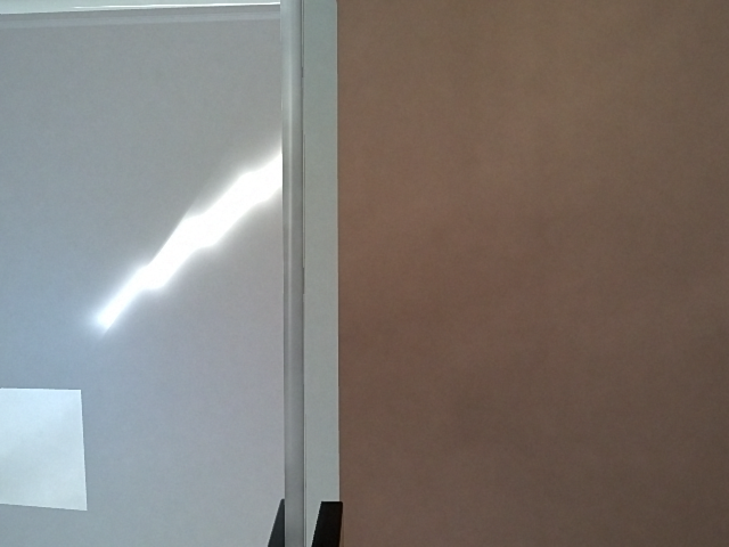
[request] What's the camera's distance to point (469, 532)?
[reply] 0.237 m.
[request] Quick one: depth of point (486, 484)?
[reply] 0.234 m.
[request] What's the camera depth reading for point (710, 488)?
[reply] 0.225 m.
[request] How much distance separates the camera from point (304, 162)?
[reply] 0.111 m.
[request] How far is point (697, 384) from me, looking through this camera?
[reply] 0.221 m.
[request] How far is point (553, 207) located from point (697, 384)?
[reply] 0.080 m.
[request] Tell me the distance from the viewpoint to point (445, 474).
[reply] 0.235 m.
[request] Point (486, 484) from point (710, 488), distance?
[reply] 0.078 m.
